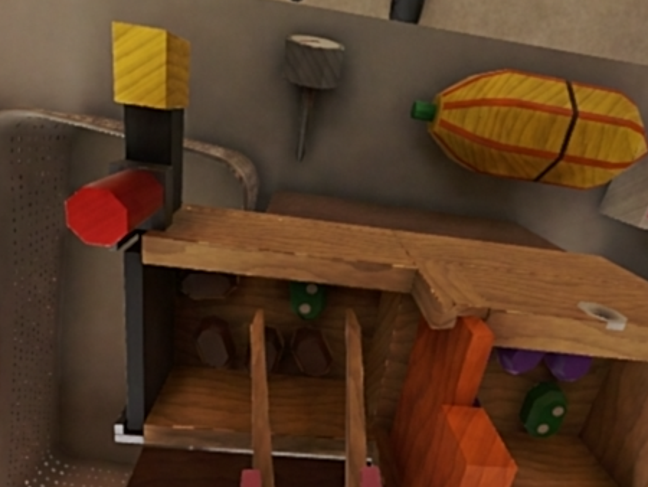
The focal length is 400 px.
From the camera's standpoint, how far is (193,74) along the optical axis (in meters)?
0.203

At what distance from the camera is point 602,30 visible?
34.92 inches

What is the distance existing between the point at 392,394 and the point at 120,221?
4.43 inches

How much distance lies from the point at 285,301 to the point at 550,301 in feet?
0.316

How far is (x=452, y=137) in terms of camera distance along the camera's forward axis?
0.184 m

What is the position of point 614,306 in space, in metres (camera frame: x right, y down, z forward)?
(0.088, 0.019, 0.120)

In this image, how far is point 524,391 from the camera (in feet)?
0.508

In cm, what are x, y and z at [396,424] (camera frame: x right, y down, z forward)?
(2.8, 6.7, 14.9)

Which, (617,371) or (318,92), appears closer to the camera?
(617,371)

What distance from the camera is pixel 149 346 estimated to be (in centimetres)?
14.0

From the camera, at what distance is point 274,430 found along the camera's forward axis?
0.485 ft

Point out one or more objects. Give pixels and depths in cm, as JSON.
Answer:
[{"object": "yellow pod", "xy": [524, 131], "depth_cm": 17.3}, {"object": "thermometer", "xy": [303, 58], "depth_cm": 17.6}, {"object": "peg", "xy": [85, 215], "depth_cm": 9.5}]

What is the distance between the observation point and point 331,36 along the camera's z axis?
0.199 m

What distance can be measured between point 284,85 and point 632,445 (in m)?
0.209

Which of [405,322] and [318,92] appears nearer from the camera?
[405,322]

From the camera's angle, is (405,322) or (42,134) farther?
(42,134)

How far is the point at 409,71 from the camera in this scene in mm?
206

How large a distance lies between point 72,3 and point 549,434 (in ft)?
0.907
